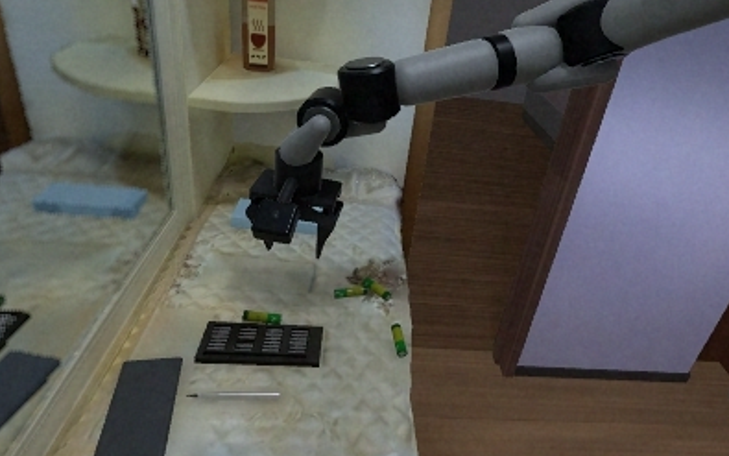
**From the camera, how far is the spot at column 35, row 335?
[a] 0.495 m
[b] 1.327 m
[c] 0.302 m
[d] 0.811 m**
a

**Camera-to-spot at column 218, row 178 range?
[a] 2.173 m
[b] 1.013 m**
b

**How far would I have to move to get from the spot at column 35, row 335 to the brown bottle at column 261, row 48 in a straight line?
[a] 0.278 m
[b] 0.591 m**
b

**Estimate the distance between the camera and the brown bottle at column 261, row 48.
[a] 1.645 m
[b] 0.490 m
[c] 3.015 m
[d] 0.898 m**
d

